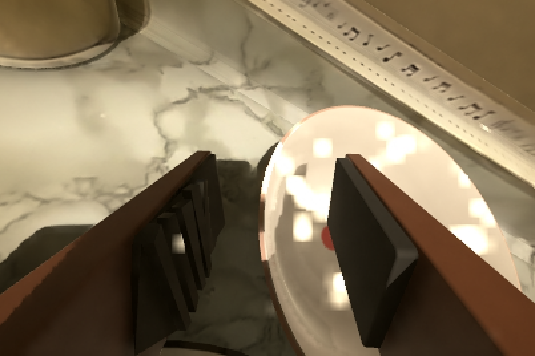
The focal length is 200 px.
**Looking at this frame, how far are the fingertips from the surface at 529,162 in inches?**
Approx. 7.6 inches.

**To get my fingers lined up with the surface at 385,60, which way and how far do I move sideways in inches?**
Right: 2.7 inches.

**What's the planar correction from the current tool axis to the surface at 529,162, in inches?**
Right: 6.9 inches / down: 0.8 inches.

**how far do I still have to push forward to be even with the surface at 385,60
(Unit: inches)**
Approx. 3.8 inches.

